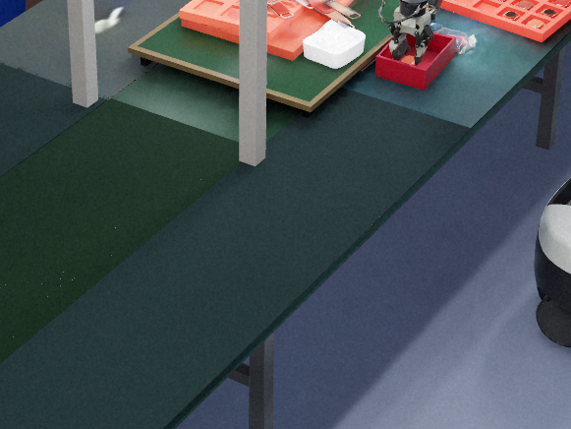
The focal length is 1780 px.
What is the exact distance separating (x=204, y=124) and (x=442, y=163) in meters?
0.502

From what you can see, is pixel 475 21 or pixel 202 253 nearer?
pixel 202 253

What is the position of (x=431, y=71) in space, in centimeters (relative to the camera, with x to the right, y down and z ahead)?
(31.6, -30.9, 384.3)

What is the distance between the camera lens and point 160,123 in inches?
146.39

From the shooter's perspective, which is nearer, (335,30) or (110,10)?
(335,30)

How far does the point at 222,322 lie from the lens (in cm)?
315.2

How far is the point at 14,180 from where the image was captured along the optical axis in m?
3.530

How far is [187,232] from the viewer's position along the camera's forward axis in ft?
11.084

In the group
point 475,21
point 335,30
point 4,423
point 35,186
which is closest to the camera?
point 4,423

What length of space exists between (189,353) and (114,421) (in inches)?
8.41

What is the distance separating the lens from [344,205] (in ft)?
11.366

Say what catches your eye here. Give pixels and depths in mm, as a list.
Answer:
- red tray (485, 10): 4119 mm

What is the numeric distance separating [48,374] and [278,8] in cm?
122.1

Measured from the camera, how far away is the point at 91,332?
3.122 m

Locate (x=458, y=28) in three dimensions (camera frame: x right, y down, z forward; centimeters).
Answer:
(39.5, -42.6, 407.0)

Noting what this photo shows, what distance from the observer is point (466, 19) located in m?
4.106

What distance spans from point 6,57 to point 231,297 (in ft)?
3.363

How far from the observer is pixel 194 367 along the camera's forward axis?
3.047m
